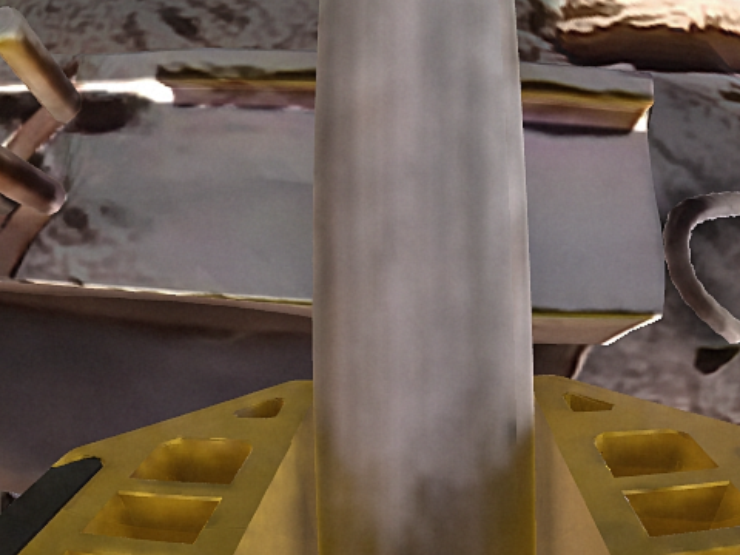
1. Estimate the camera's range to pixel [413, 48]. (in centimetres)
It's about 7.7 centimetres away.
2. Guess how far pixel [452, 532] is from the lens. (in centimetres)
The depth is 7.0 centimetres.
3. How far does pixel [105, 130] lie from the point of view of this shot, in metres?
I'd say 0.155 metres.
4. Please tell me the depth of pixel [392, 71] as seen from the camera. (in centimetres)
I'd say 7.7 centimetres.
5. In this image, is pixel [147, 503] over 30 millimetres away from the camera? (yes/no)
yes
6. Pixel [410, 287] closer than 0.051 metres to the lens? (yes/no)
no
